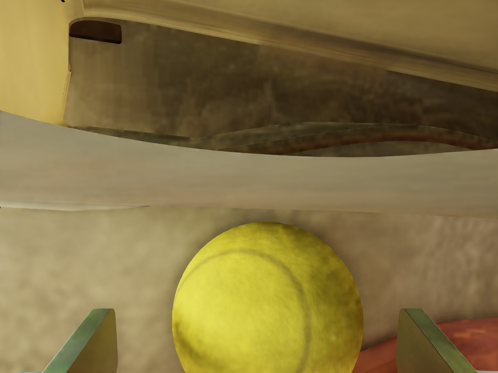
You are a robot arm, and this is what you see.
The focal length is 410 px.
forward gap from the gripper tips along the gripper's pointing direction to pixel 158,274 (centimetres) = 2.0
pixel 444,37 relative to gripper (centimetres; use signs: + is right and up and forward) = [+21.8, +14.7, +35.8]
TCP vertical move in camera frame for pixel 14,337 = down
pixel 158,274 vertical displacement from TCP boresight, wrist camera (centimetres; positive means up) = +0.7
fingertips to pixel 14,337 along approach axis (centimetres) = 1.1
pixel 158,274 lateral displacement relative to the gripper (centimetres; use signs: + is right) = -3.7
L/R of pixel 14,337 w.r.t. gripper = left
